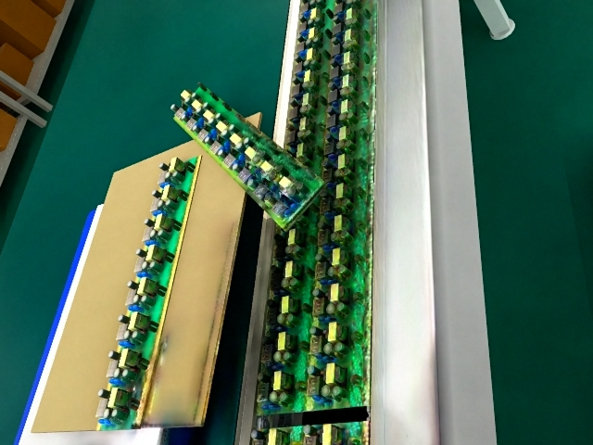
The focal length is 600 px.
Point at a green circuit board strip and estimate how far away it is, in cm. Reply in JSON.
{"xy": [259, 167], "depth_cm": 48.4}
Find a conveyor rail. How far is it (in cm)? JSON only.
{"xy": [419, 261], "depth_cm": 42.9}
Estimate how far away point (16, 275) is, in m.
0.785
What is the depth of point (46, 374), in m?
0.551
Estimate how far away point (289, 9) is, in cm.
68.9
